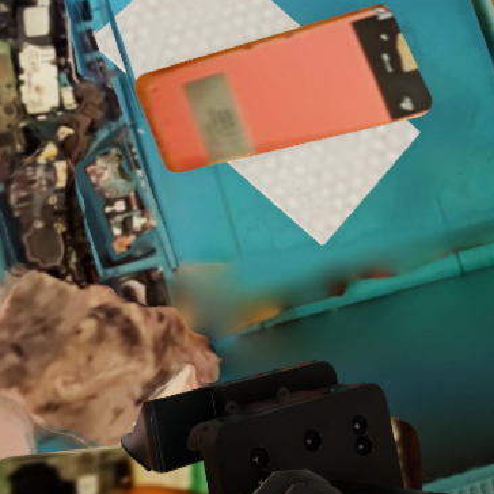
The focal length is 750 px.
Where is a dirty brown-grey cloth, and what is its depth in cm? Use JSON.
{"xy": [78, 391], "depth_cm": 39.6}
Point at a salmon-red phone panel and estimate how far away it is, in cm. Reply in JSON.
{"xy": [318, 95], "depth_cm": 43.4}
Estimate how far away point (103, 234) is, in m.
0.423
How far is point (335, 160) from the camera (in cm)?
43.3
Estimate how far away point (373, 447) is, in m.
0.219
